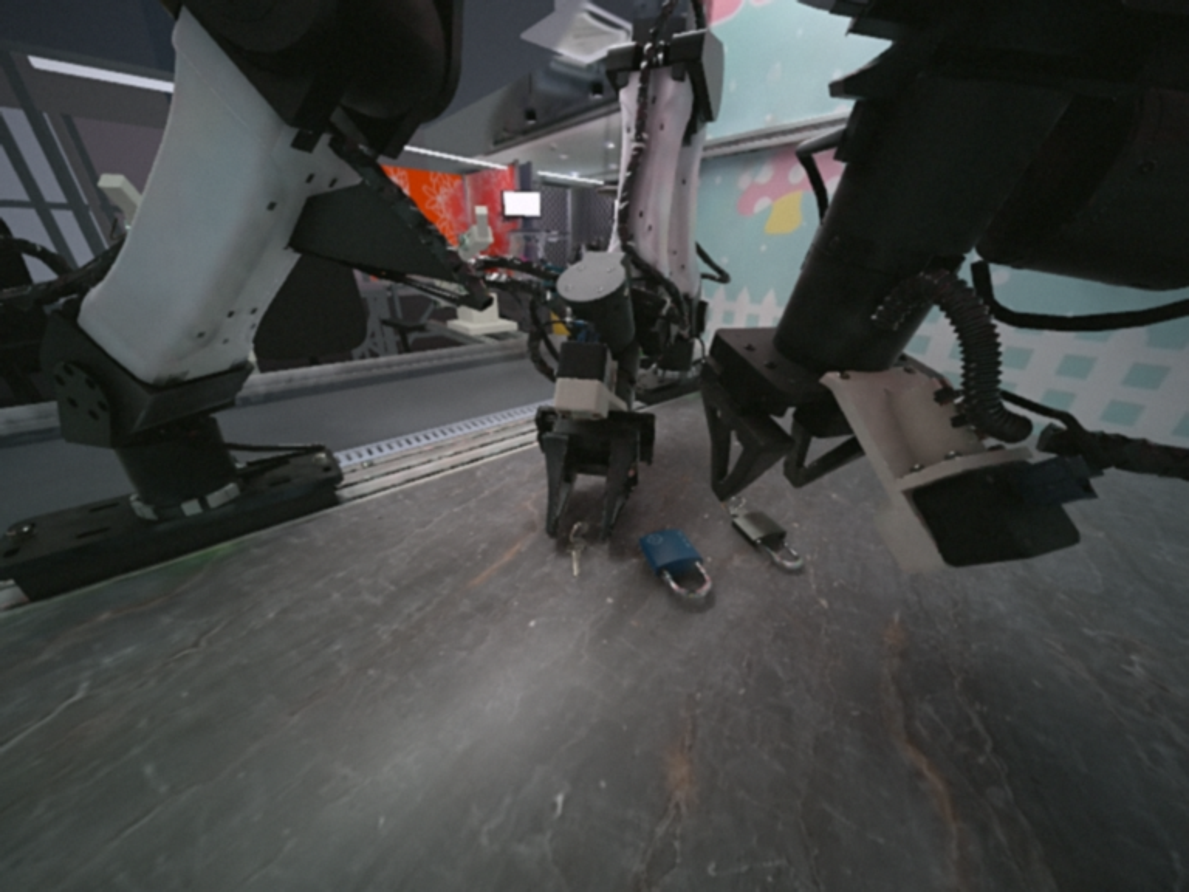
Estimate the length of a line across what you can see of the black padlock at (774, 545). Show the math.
Real span ≈ 5.9 cm
Endpoints: (743, 514), (797, 568)
Apparent span = sqrt((797 - 743)^2 + (568 - 514)^2) = 76 px
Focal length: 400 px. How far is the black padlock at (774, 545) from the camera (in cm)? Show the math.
Depth = focal length * real span / apparent span = 400 * 5.9 / 76 = 31.1 cm
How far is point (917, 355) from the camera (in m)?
0.68
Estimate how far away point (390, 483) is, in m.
0.41
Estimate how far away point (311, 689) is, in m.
0.21
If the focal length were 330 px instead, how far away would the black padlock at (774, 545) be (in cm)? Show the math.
Depth = focal length * real span / apparent span = 330 * 5.9 / 76 = 25.6 cm
